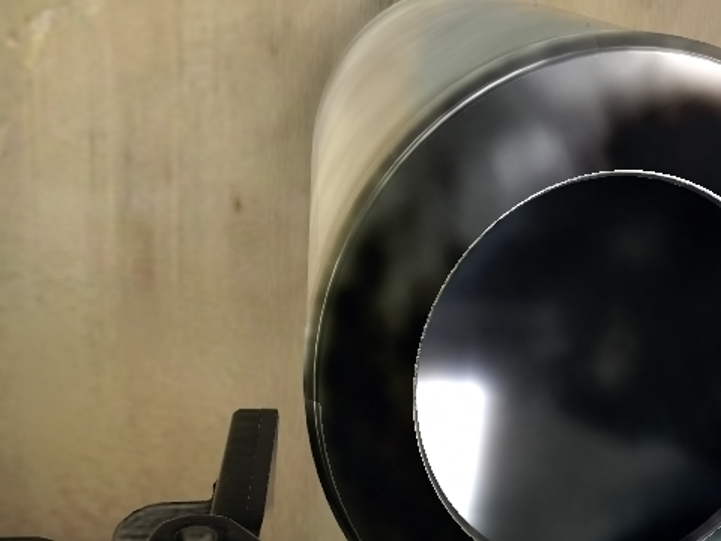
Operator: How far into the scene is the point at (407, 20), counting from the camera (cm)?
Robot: Roughly 21.8 cm.
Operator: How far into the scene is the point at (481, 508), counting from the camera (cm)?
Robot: Roughly 14.3 cm.
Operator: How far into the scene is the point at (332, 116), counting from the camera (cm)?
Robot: Roughly 21.0 cm.
